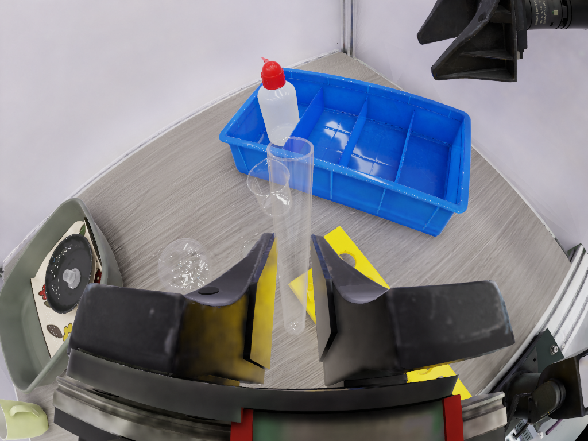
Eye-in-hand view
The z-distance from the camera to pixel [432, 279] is 327mm.
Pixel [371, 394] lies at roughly 26mm from the camera.
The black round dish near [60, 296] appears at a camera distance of 357mm.
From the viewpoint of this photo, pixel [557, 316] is 261mm away.
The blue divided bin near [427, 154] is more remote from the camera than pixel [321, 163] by 89mm.
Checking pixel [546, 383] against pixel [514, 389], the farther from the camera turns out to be pixel [514, 389].
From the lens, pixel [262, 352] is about 93mm away.
